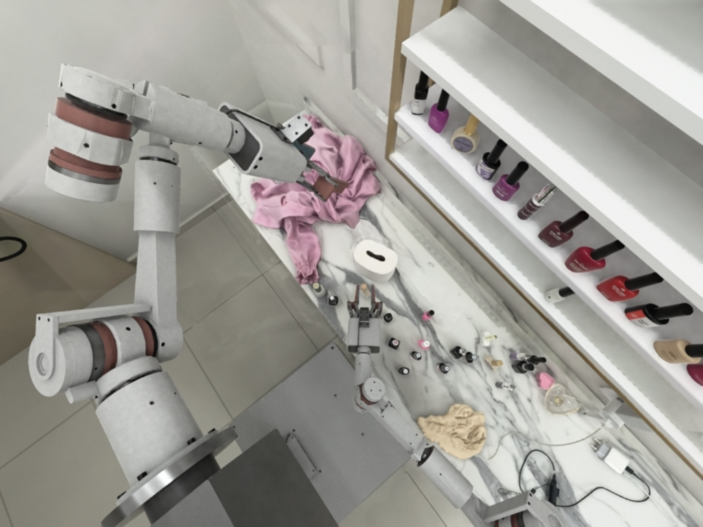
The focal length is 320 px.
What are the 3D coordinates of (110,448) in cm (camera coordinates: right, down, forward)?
(-127.4, 97.9, 168.3)

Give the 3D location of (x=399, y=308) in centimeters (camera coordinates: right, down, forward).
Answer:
(14.9, 14.0, 99.1)

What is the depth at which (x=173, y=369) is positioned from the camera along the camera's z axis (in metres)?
1.790

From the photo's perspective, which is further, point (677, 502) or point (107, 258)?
point (107, 258)

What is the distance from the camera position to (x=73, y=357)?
1.310ft

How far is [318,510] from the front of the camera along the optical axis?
0.522 m

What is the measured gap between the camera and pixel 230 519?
32.8 centimetres

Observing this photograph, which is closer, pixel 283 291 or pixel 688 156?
pixel 688 156

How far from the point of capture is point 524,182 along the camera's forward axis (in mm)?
523

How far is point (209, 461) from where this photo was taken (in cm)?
42.4

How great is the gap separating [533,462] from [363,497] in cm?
70.2

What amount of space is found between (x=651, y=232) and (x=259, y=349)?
69.33 inches

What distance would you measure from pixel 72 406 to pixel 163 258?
190.9cm

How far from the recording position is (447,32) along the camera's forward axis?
0.454 metres

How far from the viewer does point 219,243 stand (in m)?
2.007

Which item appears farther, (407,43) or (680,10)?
(407,43)

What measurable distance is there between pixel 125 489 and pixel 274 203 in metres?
1.731
